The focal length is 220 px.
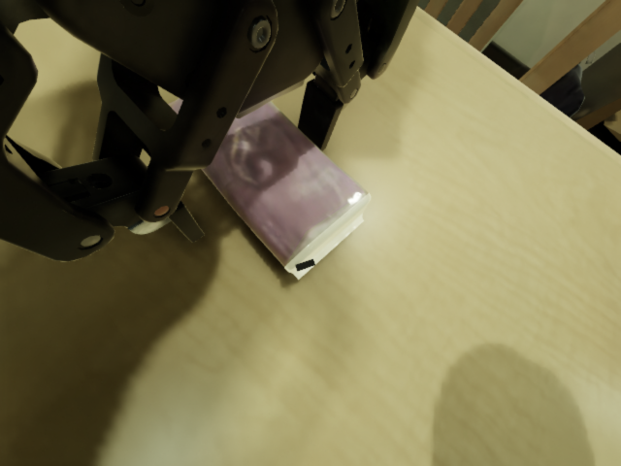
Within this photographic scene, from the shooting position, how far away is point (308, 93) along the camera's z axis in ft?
0.395

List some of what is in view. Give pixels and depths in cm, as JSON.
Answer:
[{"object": "wooden chair", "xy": [586, 31], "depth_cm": 27.8}, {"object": "purple packet", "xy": [262, 188], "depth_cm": 11.2}]

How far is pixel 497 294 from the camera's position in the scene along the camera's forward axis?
144 millimetres

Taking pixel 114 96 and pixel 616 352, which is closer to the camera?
pixel 114 96

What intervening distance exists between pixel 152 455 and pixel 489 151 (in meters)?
0.279

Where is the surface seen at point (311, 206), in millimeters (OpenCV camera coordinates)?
(1, -13, 112)

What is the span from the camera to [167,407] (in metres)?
0.095

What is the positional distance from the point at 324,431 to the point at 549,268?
18.6 cm

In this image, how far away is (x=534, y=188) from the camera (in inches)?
7.12

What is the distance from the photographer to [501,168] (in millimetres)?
180

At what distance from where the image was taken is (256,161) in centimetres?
11.7

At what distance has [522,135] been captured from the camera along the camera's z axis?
0.653ft

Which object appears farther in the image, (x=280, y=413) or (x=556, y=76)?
(x=556, y=76)

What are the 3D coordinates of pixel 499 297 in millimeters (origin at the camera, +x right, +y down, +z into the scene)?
(121, 41, 143)

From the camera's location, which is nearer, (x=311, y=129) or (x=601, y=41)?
(x=311, y=129)

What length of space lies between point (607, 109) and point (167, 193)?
1.667 meters

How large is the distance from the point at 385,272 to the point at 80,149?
0.600ft

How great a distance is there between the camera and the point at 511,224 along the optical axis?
0.539ft
